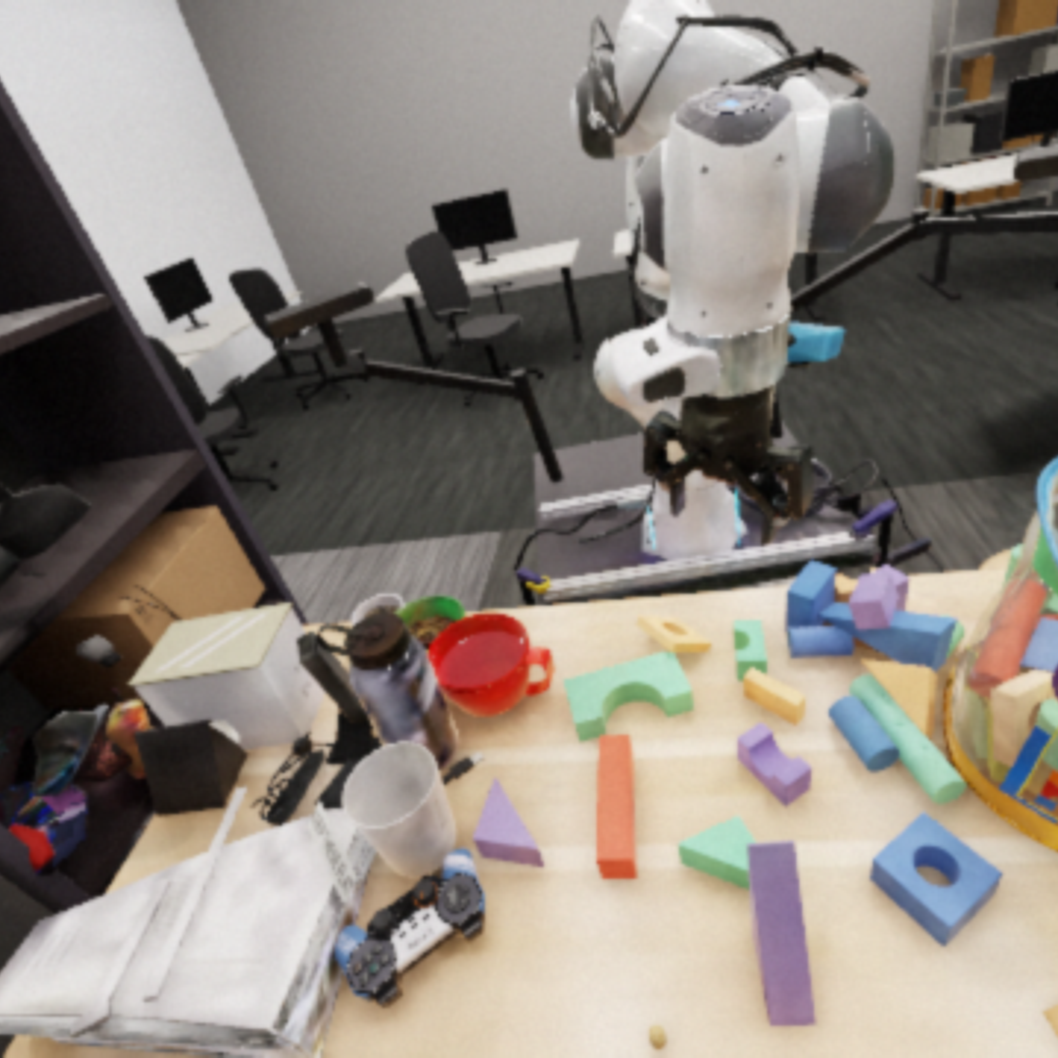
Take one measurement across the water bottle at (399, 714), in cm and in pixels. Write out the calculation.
Real size ≈ 8.8 cm
Edges: (373, 728), (443, 694)
Apparent size = √((443 − 373)² + (728 − 694)²) = 78 px
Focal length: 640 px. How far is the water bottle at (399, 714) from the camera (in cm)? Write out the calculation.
Distance = focal length × real size ÷ apparent size = 640 × 8.8 ÷ 78 = 72.2 cm
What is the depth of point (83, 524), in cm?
130.6
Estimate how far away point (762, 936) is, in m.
0.53
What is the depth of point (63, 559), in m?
1.21
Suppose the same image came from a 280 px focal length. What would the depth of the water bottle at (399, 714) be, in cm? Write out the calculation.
Distance = focal length × real size ÷ apparent size = 280 × 8.8 ÷ 78 = 31.6 cm
